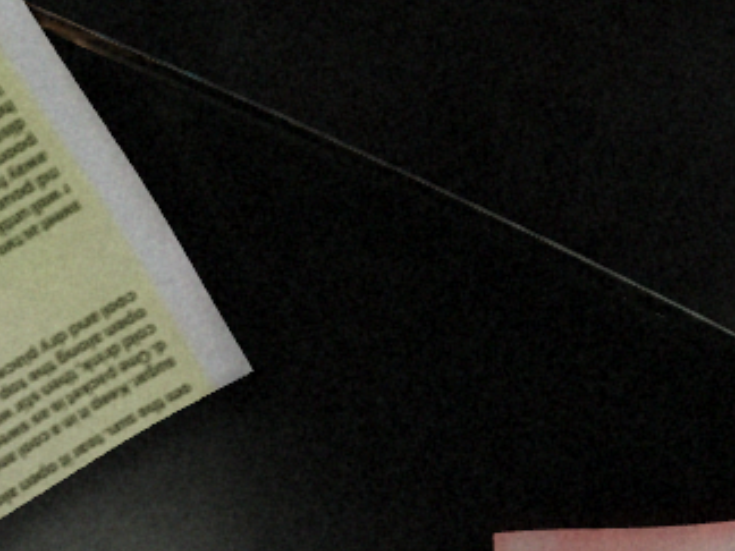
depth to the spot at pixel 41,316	161mm
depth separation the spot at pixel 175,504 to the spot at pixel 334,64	973mm
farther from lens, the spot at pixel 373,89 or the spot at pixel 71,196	The spot at pixel 373,89
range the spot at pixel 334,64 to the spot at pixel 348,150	986mm
